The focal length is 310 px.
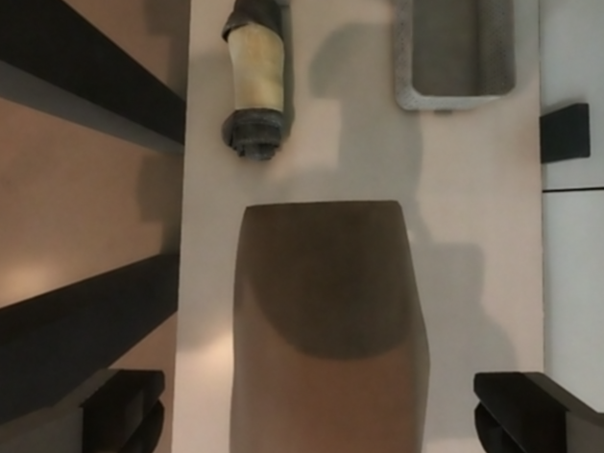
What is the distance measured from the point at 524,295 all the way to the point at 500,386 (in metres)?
0.34

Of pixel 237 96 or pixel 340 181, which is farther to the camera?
pixel 340 181

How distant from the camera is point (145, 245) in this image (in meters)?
1.13

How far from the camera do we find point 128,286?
2.315 feet

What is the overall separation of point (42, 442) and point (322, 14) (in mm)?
398

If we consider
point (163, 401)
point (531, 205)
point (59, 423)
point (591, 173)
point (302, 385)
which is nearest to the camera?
point (59, 423)

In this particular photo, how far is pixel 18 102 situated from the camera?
21.01 inches

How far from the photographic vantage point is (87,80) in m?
0.52

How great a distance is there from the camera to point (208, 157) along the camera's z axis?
348mm

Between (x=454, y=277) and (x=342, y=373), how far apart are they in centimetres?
31.5

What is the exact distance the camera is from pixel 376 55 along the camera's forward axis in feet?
1.09

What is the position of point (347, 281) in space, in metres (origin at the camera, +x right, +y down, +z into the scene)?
(0.012, 0.013, 0.086)

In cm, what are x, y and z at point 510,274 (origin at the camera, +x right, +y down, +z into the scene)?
(22.8, 4.8, 35.2)

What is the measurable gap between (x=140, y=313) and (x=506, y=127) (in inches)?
31.45

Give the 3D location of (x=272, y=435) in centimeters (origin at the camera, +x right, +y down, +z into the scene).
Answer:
(-0.7, 5.1, 8.7)

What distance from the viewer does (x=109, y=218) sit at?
3.693ft

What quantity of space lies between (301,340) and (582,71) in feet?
1.27

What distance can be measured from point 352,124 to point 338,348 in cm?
30.2

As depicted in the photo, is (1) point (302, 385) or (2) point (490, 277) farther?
(2) point (490, 277)

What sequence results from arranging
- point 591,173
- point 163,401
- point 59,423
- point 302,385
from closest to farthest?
point 59,423 < point 302,385 < point 591,173 < point 163,401

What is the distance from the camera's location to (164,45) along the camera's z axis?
106.8cm

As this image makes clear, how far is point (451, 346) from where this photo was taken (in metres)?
0.36

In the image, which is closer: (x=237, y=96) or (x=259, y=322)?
(x=259, y=322)
